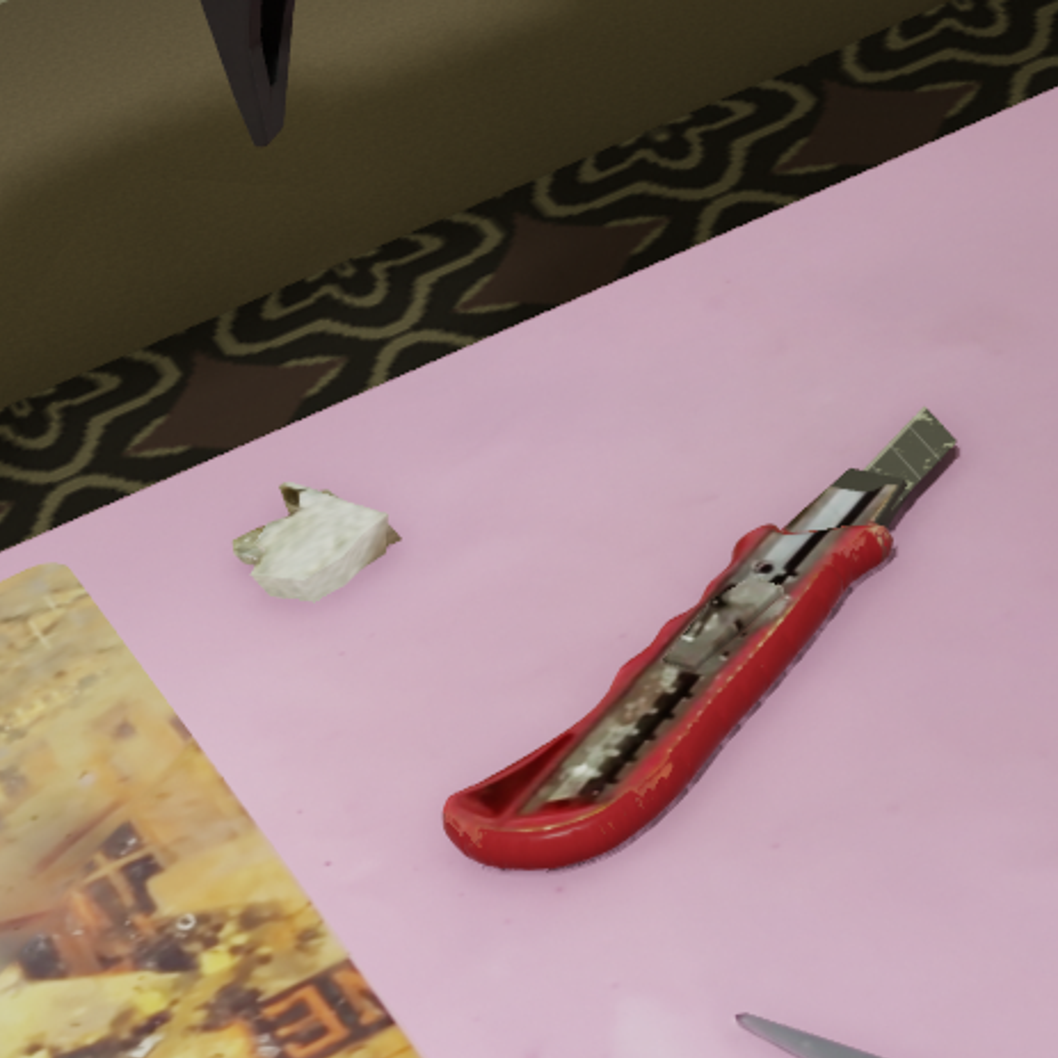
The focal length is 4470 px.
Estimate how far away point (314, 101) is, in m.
2.966
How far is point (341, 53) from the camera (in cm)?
300.8
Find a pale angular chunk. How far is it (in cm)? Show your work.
Position in the image: (302, 567)
Endpoints: (255, 582), (353, 502)
Span in pixels = √((353 - 255)² + (582 - 502)²) = 127 px
True span ≈ 3.6 cm
Depth = focal length · true span / span in pixels = 4470 · 3.6 / 127 = 126.7 cm
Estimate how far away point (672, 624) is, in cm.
119.5
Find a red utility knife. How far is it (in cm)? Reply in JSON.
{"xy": [563, 789], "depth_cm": 115.1}
